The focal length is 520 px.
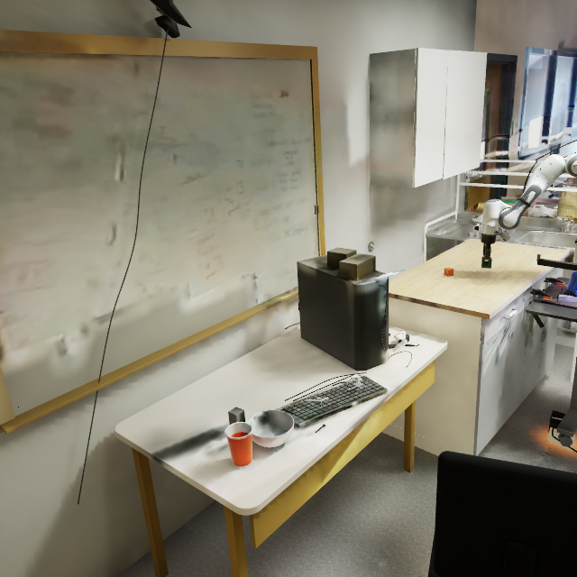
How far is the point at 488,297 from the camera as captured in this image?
2617 mm

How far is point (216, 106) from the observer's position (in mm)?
2214

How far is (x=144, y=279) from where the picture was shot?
2085 millimetres

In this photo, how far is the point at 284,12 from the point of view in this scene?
7.993 ft

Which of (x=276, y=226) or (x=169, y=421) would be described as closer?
(x=169, y=421)

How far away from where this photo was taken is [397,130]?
3.033 metres

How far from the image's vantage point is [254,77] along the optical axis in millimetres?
2351

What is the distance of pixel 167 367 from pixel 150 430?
33.0 cm

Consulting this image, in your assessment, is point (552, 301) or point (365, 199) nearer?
point (552, 301)

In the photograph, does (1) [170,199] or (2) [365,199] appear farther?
(2) [365,199]

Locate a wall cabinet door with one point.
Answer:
(455, 154)

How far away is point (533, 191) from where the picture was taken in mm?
2598

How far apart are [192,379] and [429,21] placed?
9.230ft

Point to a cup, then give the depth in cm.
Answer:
(243, 429), 180.4 cm

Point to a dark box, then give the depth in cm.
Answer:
(352, 266), 223.5 cm

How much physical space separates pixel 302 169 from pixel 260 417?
1353mm

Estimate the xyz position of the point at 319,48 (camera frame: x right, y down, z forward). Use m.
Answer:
(0.159, -1.231, 2.671)

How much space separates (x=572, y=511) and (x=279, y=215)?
70.95 inches

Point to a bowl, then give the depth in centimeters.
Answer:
[264, 427], 195.5 centimeters

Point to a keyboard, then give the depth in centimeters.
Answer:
(328, 407), 203.9 centimeters

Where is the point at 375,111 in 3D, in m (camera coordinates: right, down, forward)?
(0.515, -1.049, 3.086)

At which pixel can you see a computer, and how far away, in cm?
[334, 323], 240.7 cm

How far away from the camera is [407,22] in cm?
326.4
